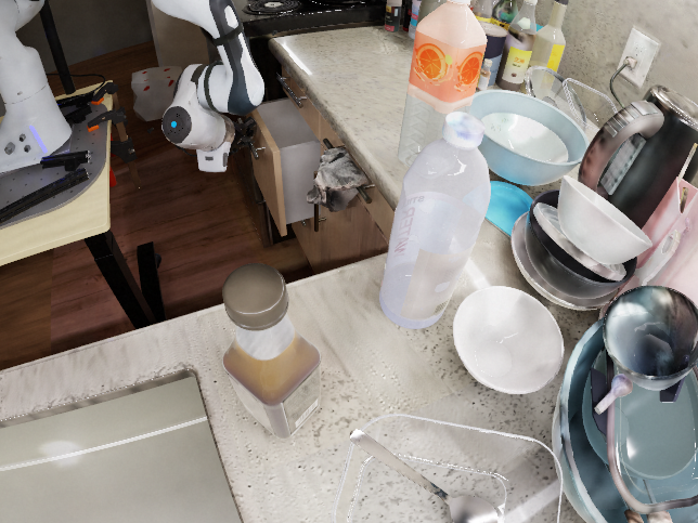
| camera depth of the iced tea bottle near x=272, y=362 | 269 millimetres |
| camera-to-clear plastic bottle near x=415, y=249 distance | 366 millimetres |
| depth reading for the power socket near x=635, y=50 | 640 millimetres |
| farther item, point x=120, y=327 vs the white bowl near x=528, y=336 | point x=120, y=327 |
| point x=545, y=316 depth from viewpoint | 426 millimetres |
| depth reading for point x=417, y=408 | 411 millimetres |
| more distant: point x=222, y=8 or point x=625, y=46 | point x=625, y=46 |
